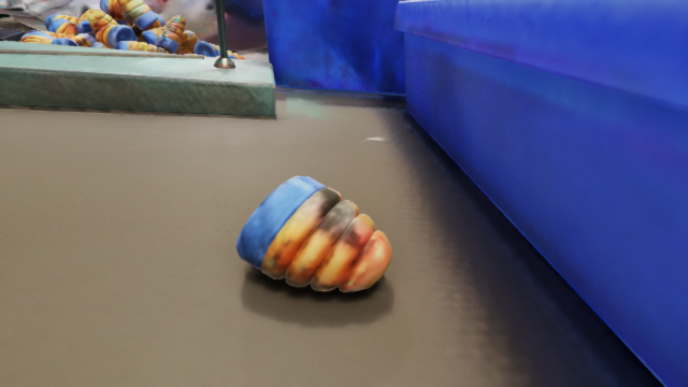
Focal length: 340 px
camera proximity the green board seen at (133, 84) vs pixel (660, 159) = pixel (660, 159)
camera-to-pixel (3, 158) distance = 12.6 cm
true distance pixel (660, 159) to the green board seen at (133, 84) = 21.5 cm
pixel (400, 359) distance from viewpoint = 6.7 cm
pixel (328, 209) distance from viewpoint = 7.7 cm
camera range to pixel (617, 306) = 7.3 cm
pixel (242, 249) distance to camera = 7.3 cm
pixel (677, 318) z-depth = 6.0 cm
